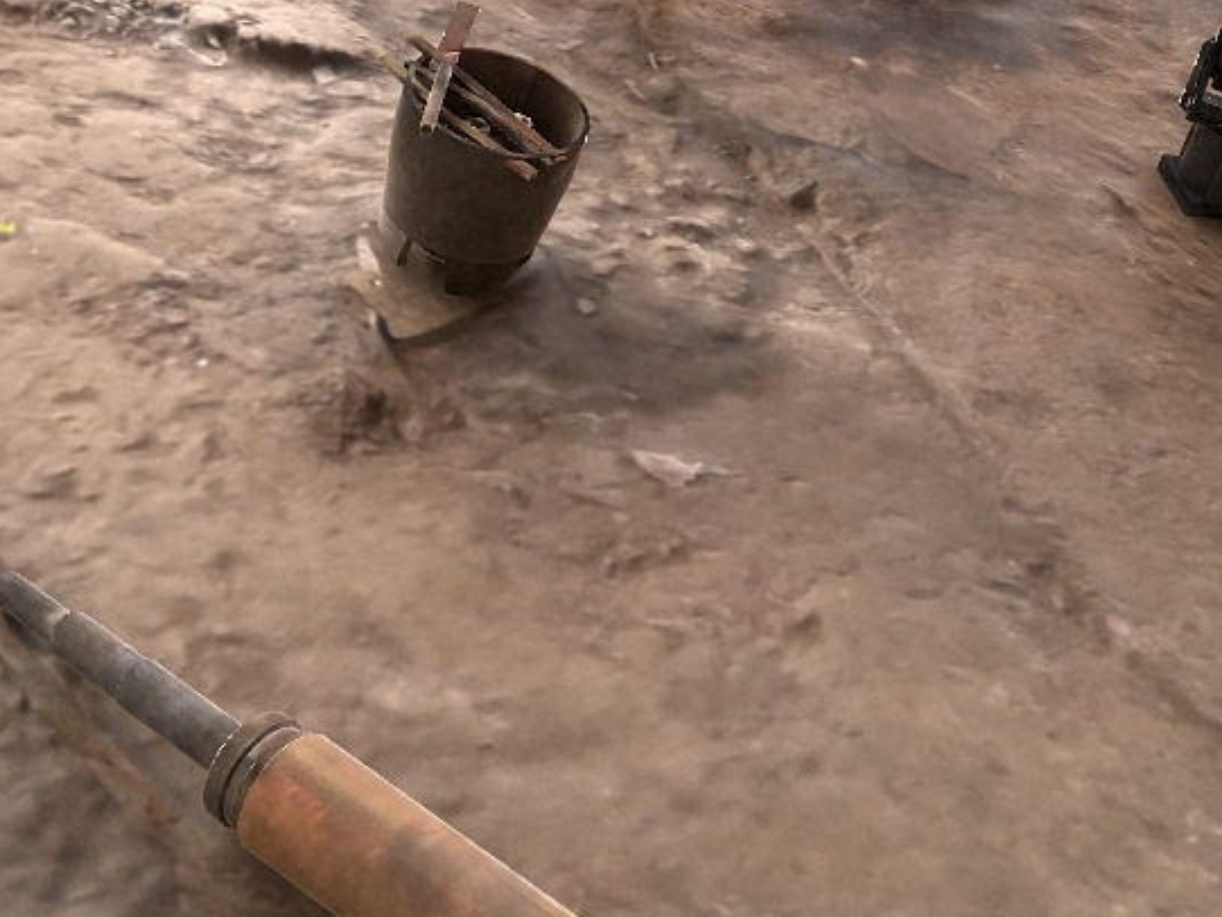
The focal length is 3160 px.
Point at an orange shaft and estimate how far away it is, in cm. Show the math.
Pixel: (285, 791)
Edges: (228, 828), (300, 727)
Size in the image = √((300 − 228)² + (828 − 727)²) = 124 px
Real size ≈ 6.6 cm
Distance = focal length × real size / size in the image = 3160 × 6.6 / 124 = 168.2 cm
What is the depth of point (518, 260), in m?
2.123
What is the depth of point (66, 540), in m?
1.847
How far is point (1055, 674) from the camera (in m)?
1.967
